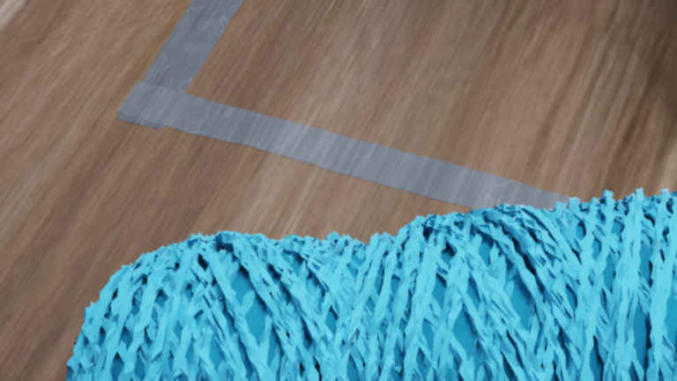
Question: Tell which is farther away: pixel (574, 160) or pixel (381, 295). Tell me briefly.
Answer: Probably pixel (574, 160).

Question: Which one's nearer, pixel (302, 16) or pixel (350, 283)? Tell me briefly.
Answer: Pixel (350, 283), it seems.

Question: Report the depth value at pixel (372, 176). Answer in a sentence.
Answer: I'd say 67.7 centimetres.

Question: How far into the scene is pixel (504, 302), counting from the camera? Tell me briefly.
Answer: Maybe 50.3 centimetres.

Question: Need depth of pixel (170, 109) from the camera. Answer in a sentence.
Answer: It's 71.0 centimetres away.

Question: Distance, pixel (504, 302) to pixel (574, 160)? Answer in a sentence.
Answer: I'd say 19.2 centimetres.

